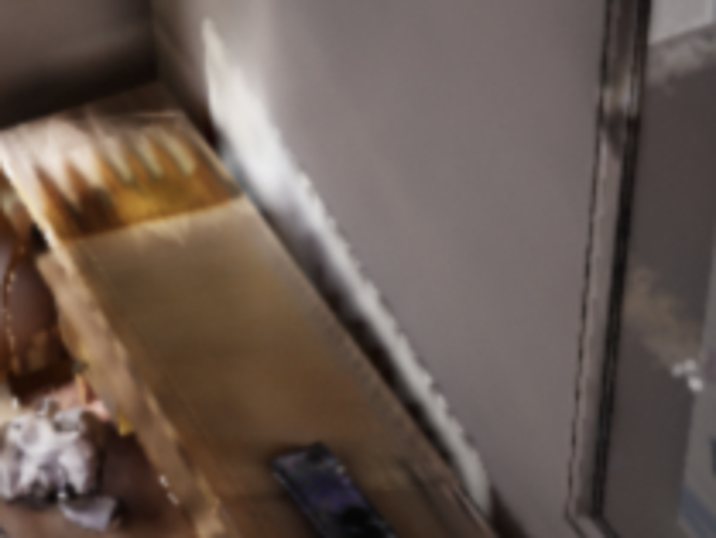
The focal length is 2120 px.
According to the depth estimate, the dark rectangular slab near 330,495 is 7 ft from the camera.
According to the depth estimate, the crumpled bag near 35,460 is 9 ft from the camera.
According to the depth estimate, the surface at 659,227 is 6 ft from the camera.
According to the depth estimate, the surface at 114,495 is 9 ft from the camera.
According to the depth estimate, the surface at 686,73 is 5 ft from the camera.
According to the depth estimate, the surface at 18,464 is 9 ft from the camera.
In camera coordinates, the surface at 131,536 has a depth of 9 ft.
